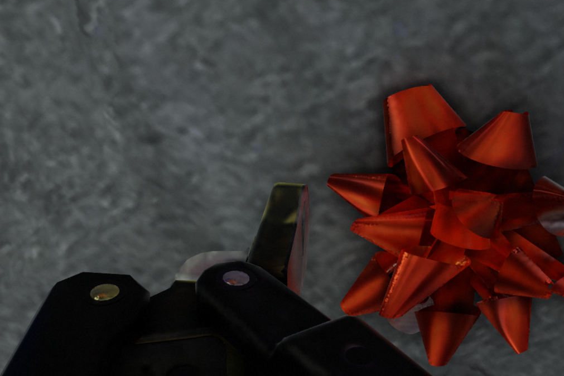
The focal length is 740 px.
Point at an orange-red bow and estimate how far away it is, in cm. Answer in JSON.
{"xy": [461, 210], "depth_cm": 15.9}
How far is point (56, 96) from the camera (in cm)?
18.4
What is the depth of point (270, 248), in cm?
12.7
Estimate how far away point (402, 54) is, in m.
0.176
